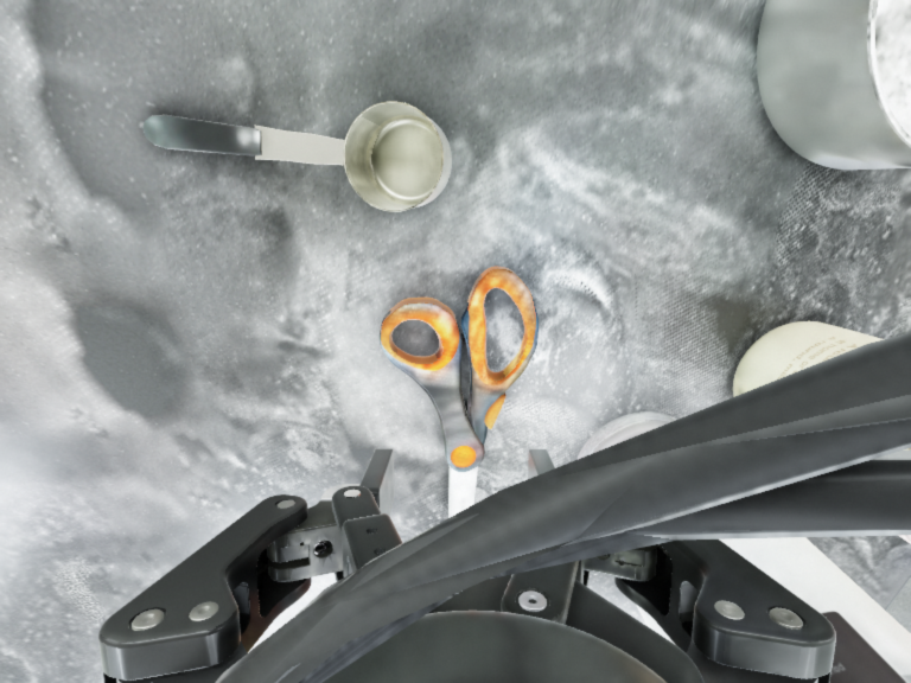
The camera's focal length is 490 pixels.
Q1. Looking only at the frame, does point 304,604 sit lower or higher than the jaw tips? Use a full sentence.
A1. In the frame, point 304,604 appears lower than the jaw tips.

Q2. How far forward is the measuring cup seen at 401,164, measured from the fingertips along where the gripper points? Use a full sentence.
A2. The axial distance from the jaws to the measuring cup seen at 401,164 is 43mm.

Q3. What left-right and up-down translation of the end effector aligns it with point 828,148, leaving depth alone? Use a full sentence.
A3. Lining up the fingers on point 828,148 means moving them 164mm to the right and 133mm up.

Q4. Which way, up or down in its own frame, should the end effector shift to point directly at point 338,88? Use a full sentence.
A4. To aim directly at point 338,88, the end effector must shift, in its own frame, up.

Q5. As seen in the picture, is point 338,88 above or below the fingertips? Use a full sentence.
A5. Point 338,88 appears above the fingertips in the picture.

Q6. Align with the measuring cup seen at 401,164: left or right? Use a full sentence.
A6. To bring the tool in line with the measuring cup seen at 401,164, nudge it left.

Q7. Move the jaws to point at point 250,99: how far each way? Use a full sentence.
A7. You point straight at point 250,99 after moving 91mm to the left and 153mm up.

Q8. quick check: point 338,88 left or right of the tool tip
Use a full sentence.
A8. To line up with point 338,88, the gripper must shift left.

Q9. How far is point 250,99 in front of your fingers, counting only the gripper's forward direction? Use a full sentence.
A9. The forward distance from the fingertips along the gripper's pointing direction to point 250,99 is 38mm.

